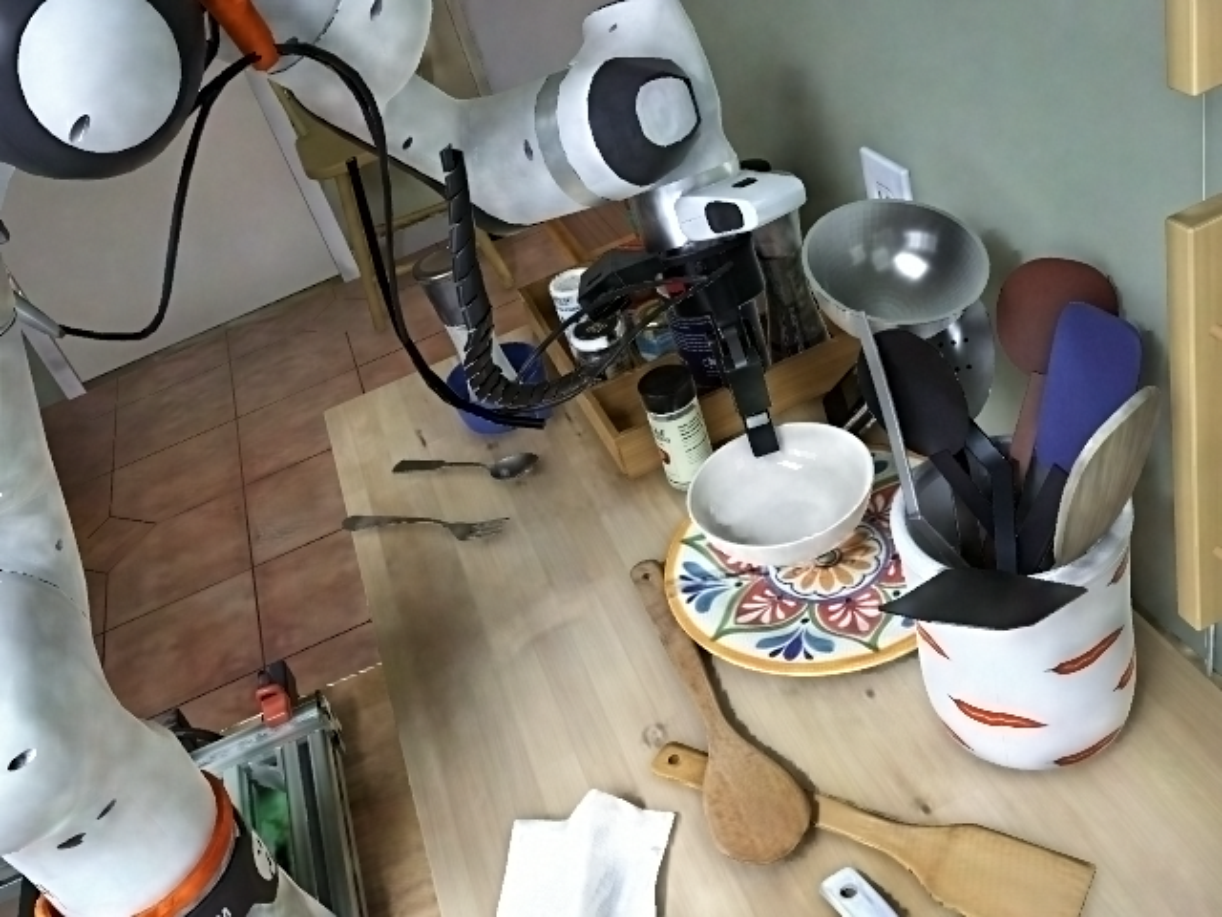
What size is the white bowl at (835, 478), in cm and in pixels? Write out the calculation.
Actual span ≈ 14.4 cm
Edges: (687, 493), (870, 493)
Apparent span = 870 - 687 = 183 px
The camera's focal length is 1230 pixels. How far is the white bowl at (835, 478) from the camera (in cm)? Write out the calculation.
Depth = focal length * actual span / apparent span = 1230 * 14.4 / 183 = 96.8 cm
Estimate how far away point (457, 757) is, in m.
0.95
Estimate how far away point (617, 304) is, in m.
0.88
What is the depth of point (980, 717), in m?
0.78
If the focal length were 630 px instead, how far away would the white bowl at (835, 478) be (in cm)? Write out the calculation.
Depth = focal length * actual span / apparent span = 630 * 14.4 / 183 = 49.6 cm
